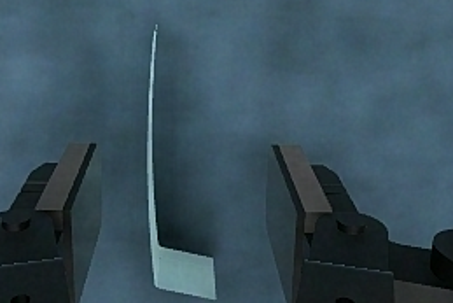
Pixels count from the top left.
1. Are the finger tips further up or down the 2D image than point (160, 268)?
up
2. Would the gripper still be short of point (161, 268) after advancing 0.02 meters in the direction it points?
no
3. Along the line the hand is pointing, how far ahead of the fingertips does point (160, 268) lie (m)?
0.010
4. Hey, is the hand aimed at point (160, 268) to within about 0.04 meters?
yes
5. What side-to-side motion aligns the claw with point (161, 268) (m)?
left 0.006
